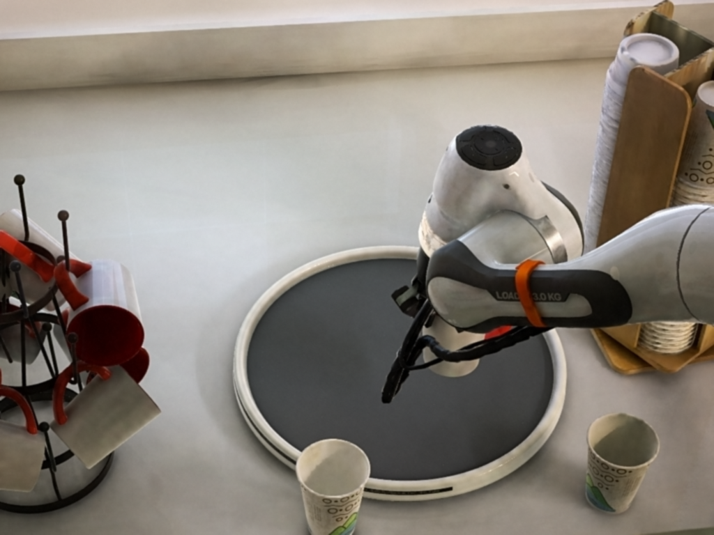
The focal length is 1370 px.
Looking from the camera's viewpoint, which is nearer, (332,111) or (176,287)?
(176,287)

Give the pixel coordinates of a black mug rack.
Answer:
(30,312)

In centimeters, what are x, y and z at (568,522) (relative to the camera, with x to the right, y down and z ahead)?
(26.8, 32.3, 173.9)

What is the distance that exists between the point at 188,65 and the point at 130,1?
15.5 centimetres

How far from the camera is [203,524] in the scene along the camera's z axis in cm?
172.1

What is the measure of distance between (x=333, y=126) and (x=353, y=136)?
4.4 cm

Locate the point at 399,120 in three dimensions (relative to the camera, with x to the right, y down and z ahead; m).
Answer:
(0.073, -0.252, 2.350)

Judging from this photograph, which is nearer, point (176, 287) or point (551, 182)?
point (176, 287)

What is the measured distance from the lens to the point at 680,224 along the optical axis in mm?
1229

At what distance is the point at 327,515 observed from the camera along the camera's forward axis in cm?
165.4

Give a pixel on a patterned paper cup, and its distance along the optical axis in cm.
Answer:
(634, 439), 173.9 cm

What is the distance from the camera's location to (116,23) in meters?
2.36

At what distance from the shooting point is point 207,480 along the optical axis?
1772mm

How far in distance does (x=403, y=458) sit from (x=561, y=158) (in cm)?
72.2

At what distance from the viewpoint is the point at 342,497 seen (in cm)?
161.9

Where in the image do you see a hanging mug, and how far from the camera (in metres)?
[112,330], 1.661 metres

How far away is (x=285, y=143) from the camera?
7.523 feet

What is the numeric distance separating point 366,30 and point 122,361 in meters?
0.99

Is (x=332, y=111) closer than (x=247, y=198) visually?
No

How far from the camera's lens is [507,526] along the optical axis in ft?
5.68
